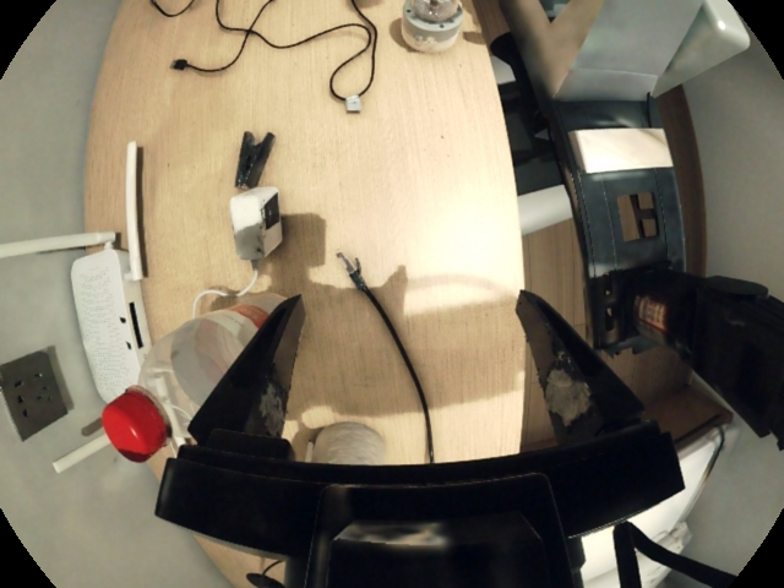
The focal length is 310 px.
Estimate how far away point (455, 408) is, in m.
0.304
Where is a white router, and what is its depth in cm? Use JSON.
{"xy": [116, 341], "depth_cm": 25.9}
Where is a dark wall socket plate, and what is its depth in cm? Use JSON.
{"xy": [64, 410], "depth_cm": 20.1}
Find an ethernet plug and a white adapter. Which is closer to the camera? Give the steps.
Ethernet plug: pixel (360, 282), depth ≈ 27.1 cm
White adapter: pixel (254, 223), depth ≈ 22.5 cm
Compare the depths: 22.5 < 27.1
Closer to the camera: white adapter
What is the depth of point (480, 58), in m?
0.244
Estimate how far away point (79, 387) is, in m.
0.241
